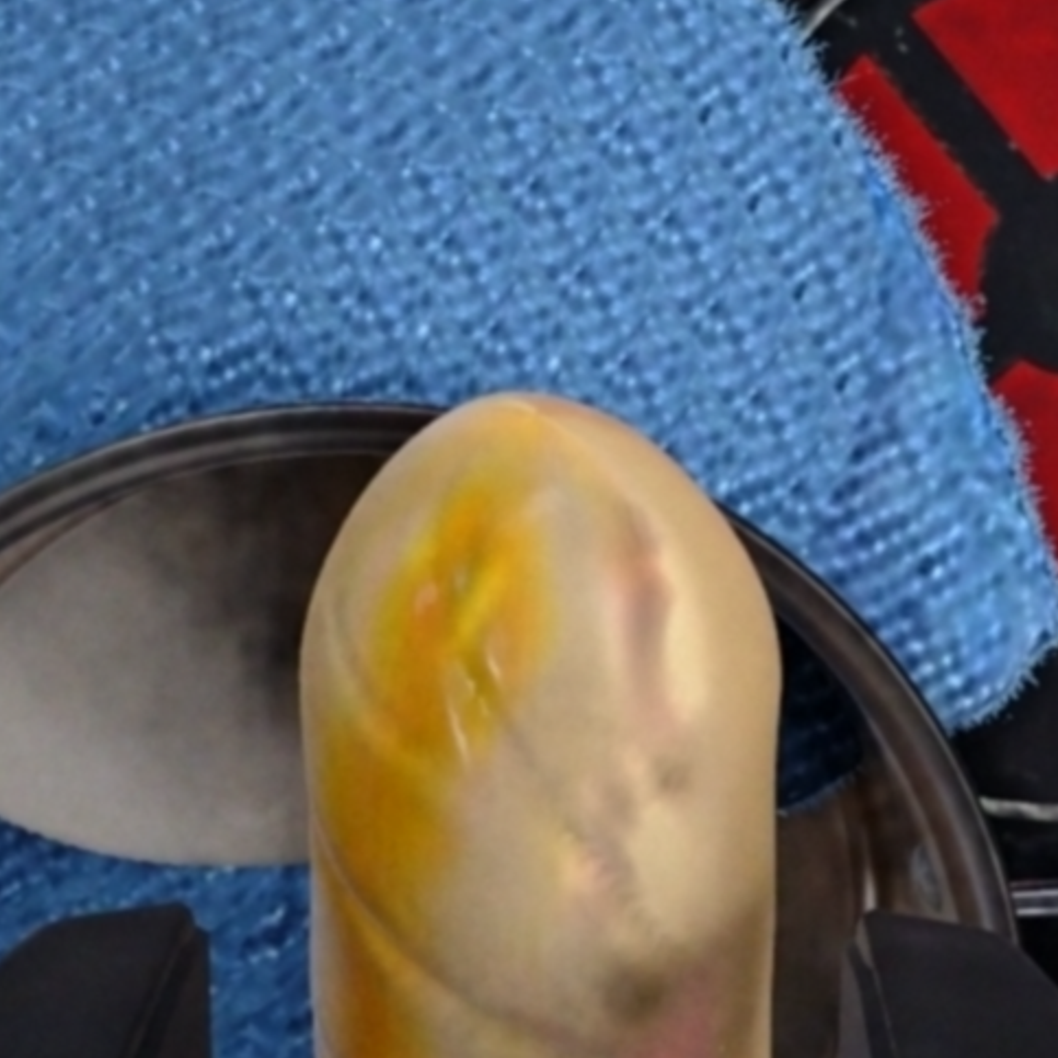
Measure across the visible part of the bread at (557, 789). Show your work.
True size ≈ 3.0 cm
Edges: (309, 789), (774, 789)
Size in pixels = 774 - 309 = 465 px
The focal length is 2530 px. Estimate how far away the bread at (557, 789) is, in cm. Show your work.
Distance from the camera = focal length · true size / size in pixels = 2530 · 3.0 / 465 = 16.3 cm
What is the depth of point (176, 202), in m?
0.199
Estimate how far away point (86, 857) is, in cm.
20.3
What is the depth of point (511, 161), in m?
0.199
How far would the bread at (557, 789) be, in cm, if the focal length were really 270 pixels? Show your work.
Distance from the camera = focal length · true size / size in pixels = 270 · 3.0 / 465 = 1.7 cm
